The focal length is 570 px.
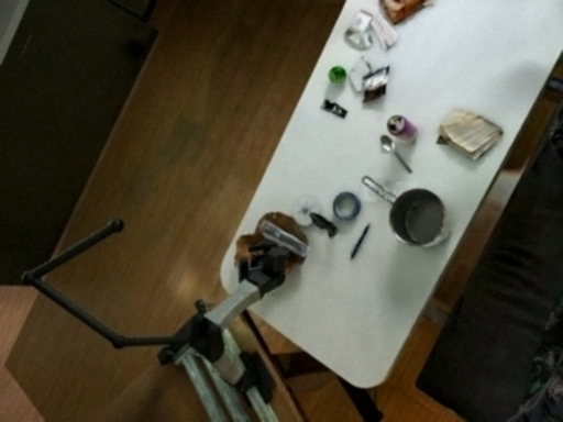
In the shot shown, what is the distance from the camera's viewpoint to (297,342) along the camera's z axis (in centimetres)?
195.1

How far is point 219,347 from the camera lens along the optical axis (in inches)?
65.62

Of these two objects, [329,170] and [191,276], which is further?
[191,276]

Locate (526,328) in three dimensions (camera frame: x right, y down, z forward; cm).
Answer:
(76.3, 36.5, 177.1)

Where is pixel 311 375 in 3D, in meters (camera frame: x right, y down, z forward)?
(0.119, 0.649, 2.241)

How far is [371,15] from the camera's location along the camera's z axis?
6.485ft

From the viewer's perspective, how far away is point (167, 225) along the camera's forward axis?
10.991 feet

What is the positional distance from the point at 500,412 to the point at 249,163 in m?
1.815

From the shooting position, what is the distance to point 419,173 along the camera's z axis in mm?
1808

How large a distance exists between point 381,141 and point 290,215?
41.8 cm

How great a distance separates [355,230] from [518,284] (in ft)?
1.771

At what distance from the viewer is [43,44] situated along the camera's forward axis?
306.8 centimetres

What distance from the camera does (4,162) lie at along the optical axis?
3.233m

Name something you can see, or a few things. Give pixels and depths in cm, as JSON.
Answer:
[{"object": "whitish flat slab", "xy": [379, 26], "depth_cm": 195.3}, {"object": "silver metal pot", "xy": [419, 220], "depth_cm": 178.1}, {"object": "purple soda can", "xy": [404, 125], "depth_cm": 173.3}]

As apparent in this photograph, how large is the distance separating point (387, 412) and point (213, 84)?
2.020 metres

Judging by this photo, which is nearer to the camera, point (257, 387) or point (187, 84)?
point (257, 387)

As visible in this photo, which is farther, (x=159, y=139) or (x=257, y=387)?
(x=159, y=139)

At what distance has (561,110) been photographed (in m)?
1.666
